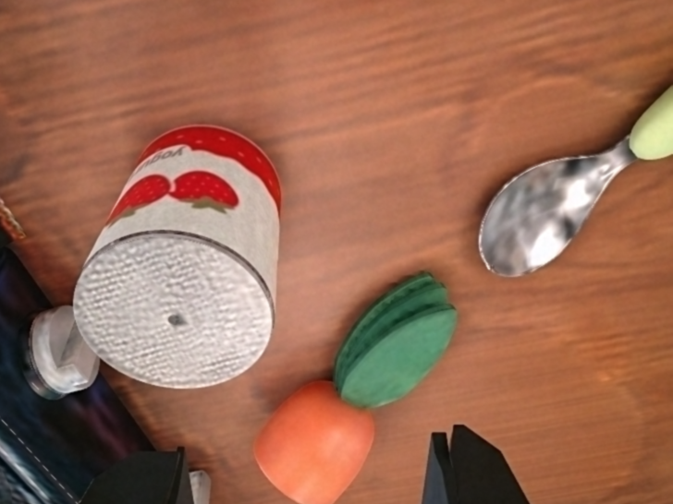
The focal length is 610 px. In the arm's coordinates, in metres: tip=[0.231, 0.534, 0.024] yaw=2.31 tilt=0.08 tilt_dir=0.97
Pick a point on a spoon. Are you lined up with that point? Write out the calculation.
Spoon: at (561, 190)
Going straight down, the gripper lands at: (307, 214)
Offset right in the picture ~ 0.078 m
Offset up in the picture ~ 0.008 m
Picture right, in the arm's axes = (cos(yaw), sin(yaw)) = (cos(2.31), sin(2.31)) = (-0.674, 0.739)
Picture up, in the arm's axes = (-sin(yaw), cos(yaw)) = (-0.739, -0.674)
Move = offset right * picture right + offset up * picture up = 0.078 * (-0.674, 0.739) + 0.008 * (-0.739, -0.674) = (-0.058, 0.052) m
Goal = tip + move = (0.231, 0.534) + (-0.058, 0.052) = (0.173, 0.586) m
Length of the move = sqrt((-0.058)**2 + 0.052**2) = 0.078 m
Lined up (within 0.02 m)? 0.078 >= 0.02, so no
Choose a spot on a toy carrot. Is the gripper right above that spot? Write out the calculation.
Toy carrot: at (397, 335)
Going straight down, the gripper lands at: (307, 214)
Offset right in the picture ~ 0.029 m
Offset up in the picture ~ -0.036 m
Picture right, in the arm's axes = (cos(yaw), sin(yaw)) = (cos(2.31), sin(2.31)) = (-0.674, 0.739)
Picture up, in the arm's axes = (-sin(yaw), cos(yaw)) = (-0.739, -0.674)
Move = offset right * picture right + offset up * picture up = 0.029 * (-0.674, 0.739) + (-0.036) * (-0.739, -0.674) = (0.007, 0.046) m
Goal = tip + move = (0.231, 0.534) + (0.007, 0.046) = (0.238, 0.580) m
Length of the move = sqrt(0.007**2 + 0.046**2) = 0.047 m
Lined up (within 0.02 m)? 0.047 >= 0.02, so no
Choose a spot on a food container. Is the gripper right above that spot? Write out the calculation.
Food container: at (151, 282)
Going straight down, the gripper lands at: (307, 214)
Offset right in the picture ~ -0.034 m
Offset up in the picture ~ 0.019 m (as if seen from straight overhead; perspective puts the point's pixel below the landing spot)
Picture right, in the arm's axes = (cos(yaw), sin(yaw)) = (cos(2.31), sin(2.31)) = (-0.674, 0.739)
Picture up, in the arm's axes = (-sin(yaw), cos(yaw)) = (-0.739, -0.674)
Move = offset right * picture right + offset up * picture up = -0.034 * (-0.674, 0.739) + 0.019 * (-0.739, -0.674) = (0.009, -0.038) m
Goal = tip + move = (0.231, 0.534) + (0.009, -0.038) = (0.240, 0.496) m
Length of the move = sqrt(0.009**2 + (-0.038)**2) = 0.039 m
Lined up (within 0.02 m)? 0.039 >= 0.02, so no
